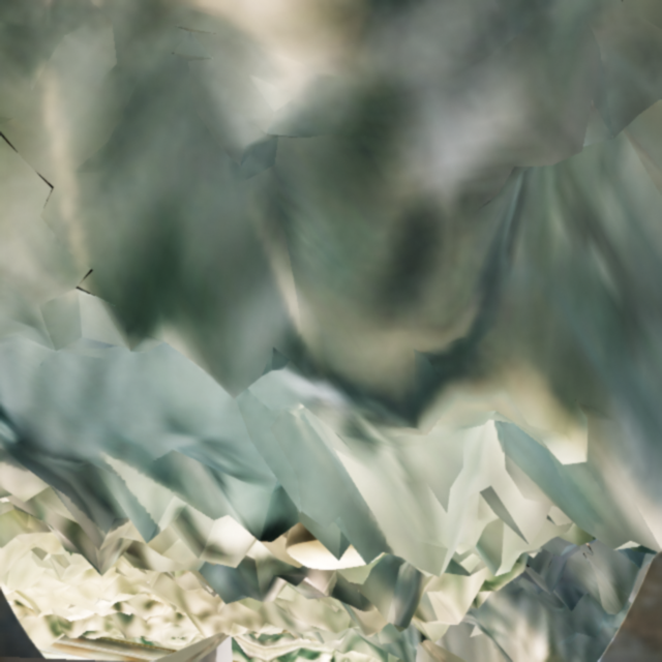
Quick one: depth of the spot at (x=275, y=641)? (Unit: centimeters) 59.5 centimeters
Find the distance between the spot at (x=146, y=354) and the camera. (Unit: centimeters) 13.7 centimeters
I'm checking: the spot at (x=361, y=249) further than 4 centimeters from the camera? Yes
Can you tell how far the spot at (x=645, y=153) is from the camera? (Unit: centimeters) 11.5 centimeters
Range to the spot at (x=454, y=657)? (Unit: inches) 5.0 inches
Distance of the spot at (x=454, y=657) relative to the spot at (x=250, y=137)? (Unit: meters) 0.096 meters
